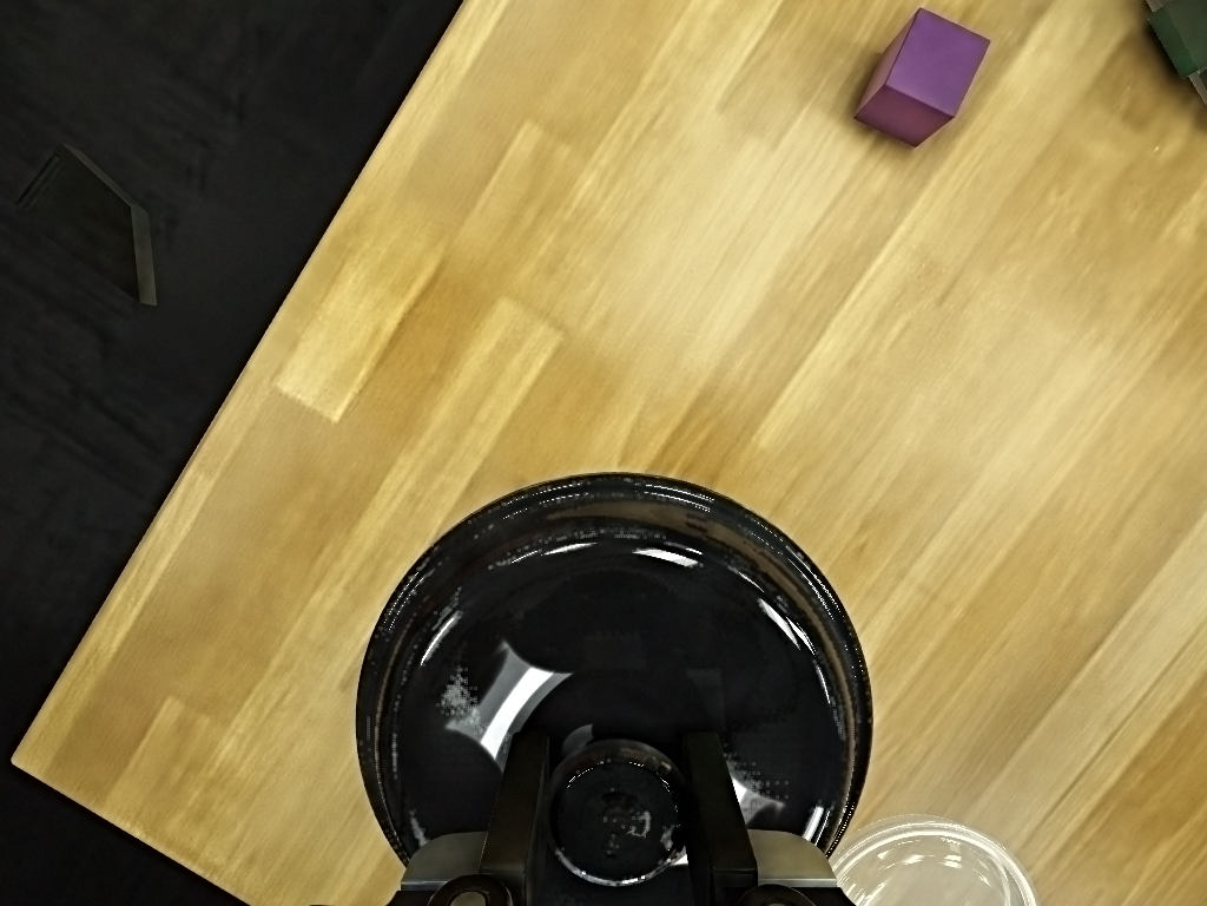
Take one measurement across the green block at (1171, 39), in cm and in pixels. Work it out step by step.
Actual span ≈ 2.5 cm
Edge pixels: (1155, 10), (1190, 74)
Apparent span = √((1190 − 1155)² + (74 − 10)²) = 73 px
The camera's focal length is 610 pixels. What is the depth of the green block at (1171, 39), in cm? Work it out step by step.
Depth = focal length × actual span / apparent span = 610 × 2.5 / 73 = 20.9 cm
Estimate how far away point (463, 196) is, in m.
0.22
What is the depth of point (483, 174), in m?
0.22
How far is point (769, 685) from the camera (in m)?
0.13
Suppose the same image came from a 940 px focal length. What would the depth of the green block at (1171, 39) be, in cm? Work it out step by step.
Depth = focal length × actual span / apparent span = 940 × 2.5 / 73 = 32.2 cm
